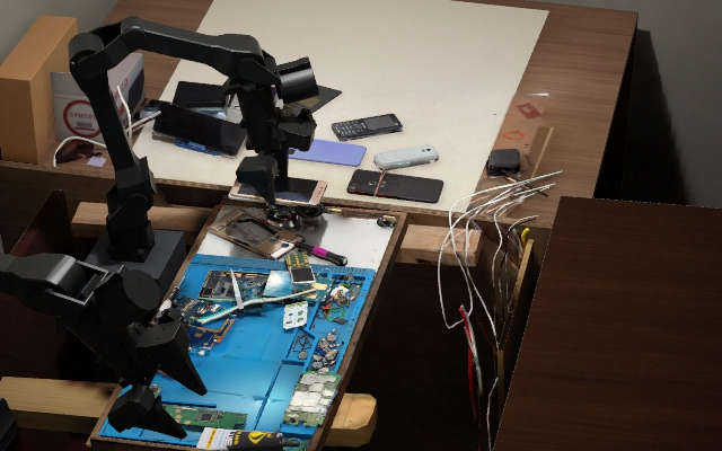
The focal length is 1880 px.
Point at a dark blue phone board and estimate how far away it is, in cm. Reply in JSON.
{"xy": [192, 308], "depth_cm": 302.1}
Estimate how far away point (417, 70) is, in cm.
366.6
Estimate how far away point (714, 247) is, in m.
3.101
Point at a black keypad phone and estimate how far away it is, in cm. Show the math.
Pixel: (363, 132)
Opposite edges: (334, 133), (400, 121)
Size in pixels = √((400 - 334)² + (133 - 121)²) = 67 px
Real size ≈ 12.6 cm
Depth = focal length · real size / size in pixels = 1880 · 12.6 / 67 = 353.6 cm
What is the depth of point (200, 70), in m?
3.662
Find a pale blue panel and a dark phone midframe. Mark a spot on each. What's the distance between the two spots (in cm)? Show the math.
Pale blue panel: at (282, 277), depth ≈ 306.6 cm
Dark phone midframe: at (219, 284), depth ≈ 307.1 cm
Gap across the image ≈ 10.4 cm
Depth gap = 307.1 - 306.6 = 0.5 cm
Total distance = √(gap across the image² + depth gap²) = √(10.4² + 0.5²) = 10.4 cm
